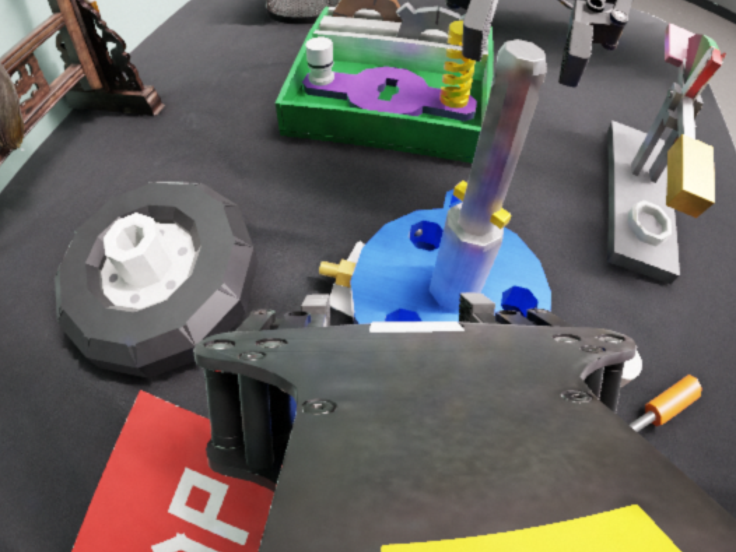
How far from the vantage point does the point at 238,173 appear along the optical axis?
0.956 ft

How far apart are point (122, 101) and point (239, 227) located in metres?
0.192

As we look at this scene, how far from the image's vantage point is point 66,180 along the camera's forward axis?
0.955ft

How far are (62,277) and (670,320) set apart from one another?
0.348m

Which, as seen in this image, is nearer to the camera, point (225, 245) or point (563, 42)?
point (225, 245)

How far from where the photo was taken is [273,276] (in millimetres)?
251

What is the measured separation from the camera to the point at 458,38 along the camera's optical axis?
248 mm

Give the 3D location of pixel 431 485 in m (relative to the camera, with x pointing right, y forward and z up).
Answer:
(0.006, 0.042, -0.020)

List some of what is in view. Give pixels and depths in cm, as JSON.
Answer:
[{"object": "purple plate", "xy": [406, 85], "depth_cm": 30.7}, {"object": "dark brown brush rack", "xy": [66, 2], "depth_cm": 23.6}, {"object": "wheel", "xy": [160, 285], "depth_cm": 22.2}, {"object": "brown disc", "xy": [381, 4], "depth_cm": 31.9}, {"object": "grey stand", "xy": [640, 158], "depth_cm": 27.1}]

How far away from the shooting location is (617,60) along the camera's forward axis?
0.389 metres

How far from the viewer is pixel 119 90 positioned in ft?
1.032

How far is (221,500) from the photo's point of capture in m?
0.143

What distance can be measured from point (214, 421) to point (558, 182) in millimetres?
277

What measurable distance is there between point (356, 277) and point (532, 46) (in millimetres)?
137

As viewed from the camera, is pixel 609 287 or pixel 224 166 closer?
pixel 609 287

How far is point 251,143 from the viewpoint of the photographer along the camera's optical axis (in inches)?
12.10

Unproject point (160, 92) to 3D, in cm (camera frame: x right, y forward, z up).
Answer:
(-17.6, 34.4, 15.5)

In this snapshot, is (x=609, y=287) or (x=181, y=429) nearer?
(x=181, y=429)
